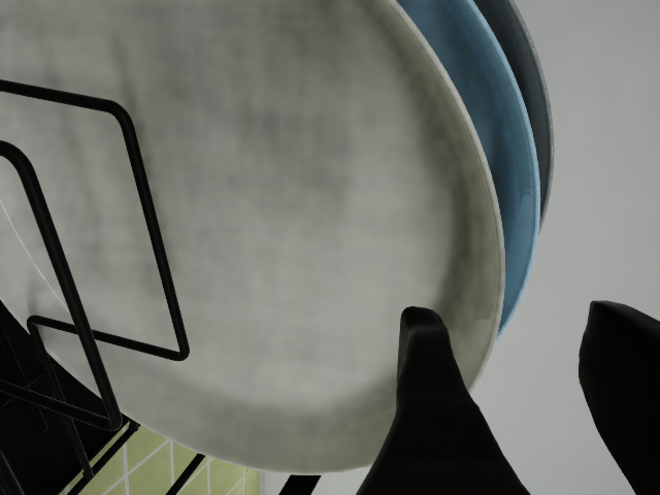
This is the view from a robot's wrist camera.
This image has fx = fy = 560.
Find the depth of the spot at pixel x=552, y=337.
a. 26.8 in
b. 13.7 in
b
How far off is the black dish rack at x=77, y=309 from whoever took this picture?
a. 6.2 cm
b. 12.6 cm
b
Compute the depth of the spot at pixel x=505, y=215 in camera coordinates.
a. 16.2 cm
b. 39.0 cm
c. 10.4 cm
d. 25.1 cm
a
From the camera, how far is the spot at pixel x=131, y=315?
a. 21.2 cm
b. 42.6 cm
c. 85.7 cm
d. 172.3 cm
a
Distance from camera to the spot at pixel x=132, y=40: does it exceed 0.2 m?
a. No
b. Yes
a
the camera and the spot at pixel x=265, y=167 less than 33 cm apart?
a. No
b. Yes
b
